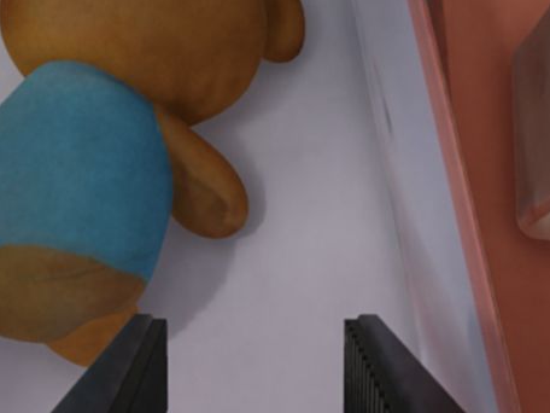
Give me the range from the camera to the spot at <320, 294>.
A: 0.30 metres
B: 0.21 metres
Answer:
A
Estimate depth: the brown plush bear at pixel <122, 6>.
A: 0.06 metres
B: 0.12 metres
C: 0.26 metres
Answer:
C
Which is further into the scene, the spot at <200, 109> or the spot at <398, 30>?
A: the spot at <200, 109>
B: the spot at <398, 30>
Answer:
A
